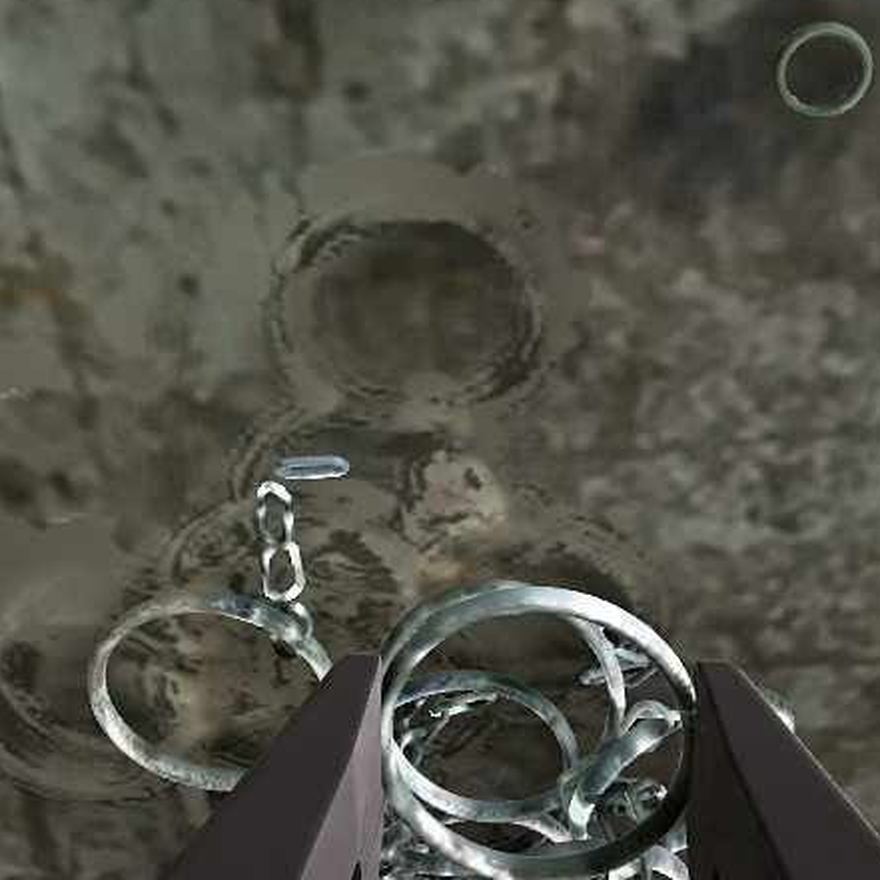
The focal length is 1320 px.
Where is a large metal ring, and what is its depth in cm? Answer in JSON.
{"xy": [467, 853], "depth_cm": 10.6}
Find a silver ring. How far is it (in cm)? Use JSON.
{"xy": [96, 685], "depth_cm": 14.0}
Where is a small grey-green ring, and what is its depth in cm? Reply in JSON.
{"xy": [785, 52], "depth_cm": 11.0}
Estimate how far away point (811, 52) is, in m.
0.113
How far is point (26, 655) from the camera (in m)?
0.143
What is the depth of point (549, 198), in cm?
11.9
